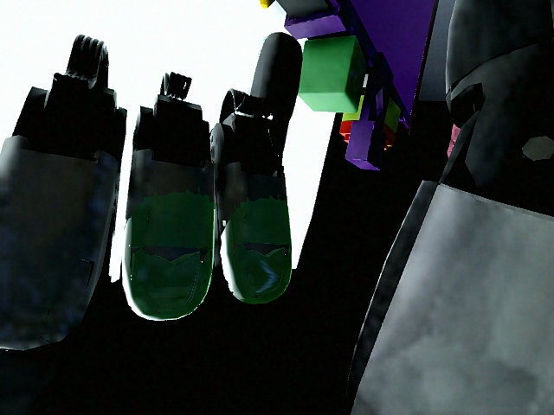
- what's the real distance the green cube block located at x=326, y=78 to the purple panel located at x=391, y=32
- About 82 millimetres
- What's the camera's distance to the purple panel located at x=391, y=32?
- About 193 millimetres
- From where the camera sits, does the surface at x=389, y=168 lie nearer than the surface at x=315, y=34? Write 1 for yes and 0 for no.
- 0
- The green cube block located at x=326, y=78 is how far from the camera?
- About 151 millimetres
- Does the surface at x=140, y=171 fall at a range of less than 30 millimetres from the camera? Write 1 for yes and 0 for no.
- 0
